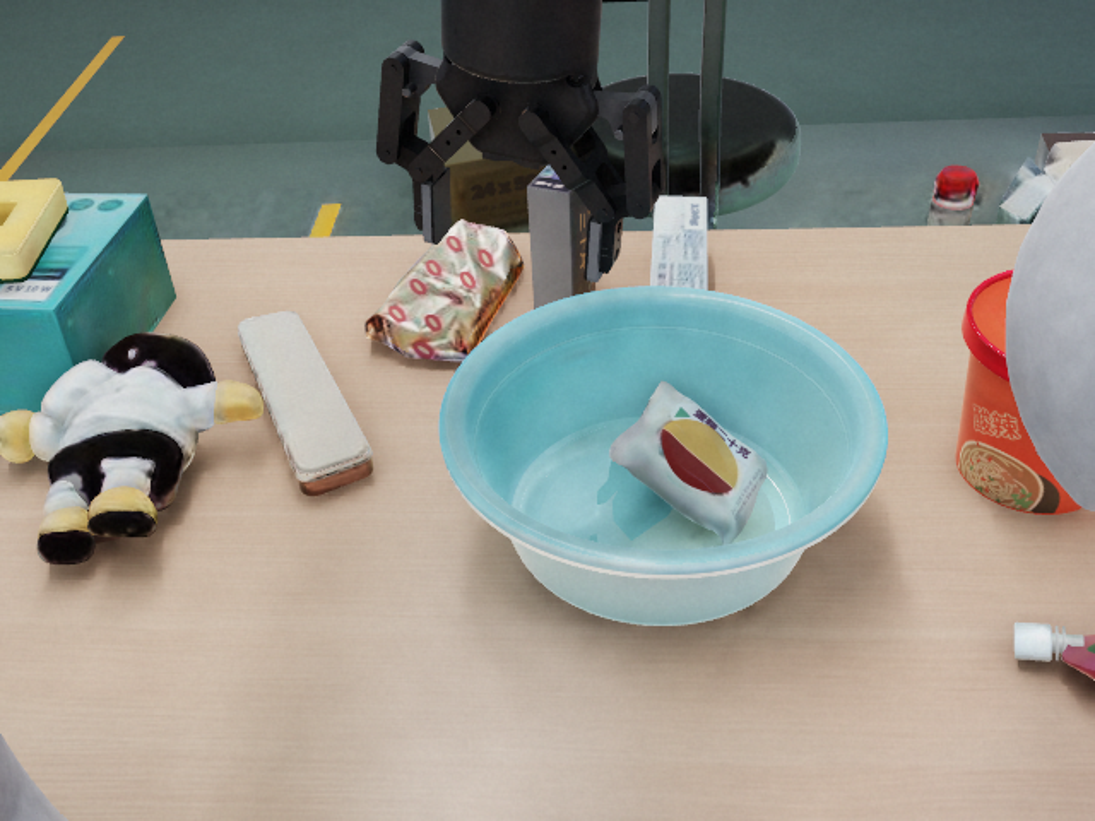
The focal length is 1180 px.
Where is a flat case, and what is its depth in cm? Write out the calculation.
Pixel: (317, 467)
Edge pixels: (268, 413), (336, 385)
Span in the image = sqrt((336 - 268)**2 + (413 - 385)**2) = 74 px
Actual span ~ 4.8 cm
Distance from the camera = focal length * actual span / span in the image = 1180 * 4.8 / 74 = 76.5 cm
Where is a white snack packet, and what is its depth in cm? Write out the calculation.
Pixel: (698, 479)
Edge pixels: (638, 419), (752, 508)
Span in the image = sqrt((752 - 638)**2 + (508 - 419)**2) = 145 px
Actual span ~ 8.7 cm
Distance from the camera = focal length * actual span / span in the image = 1180 * 8.7 / 145 = 70.8 cm
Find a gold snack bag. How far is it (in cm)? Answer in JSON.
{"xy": [474, 262], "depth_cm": 89.5}
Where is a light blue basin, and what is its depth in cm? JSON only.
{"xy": [597, 380], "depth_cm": 75.3}
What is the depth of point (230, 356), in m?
0.86
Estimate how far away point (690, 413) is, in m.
0.73
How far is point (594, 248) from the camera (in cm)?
60.4
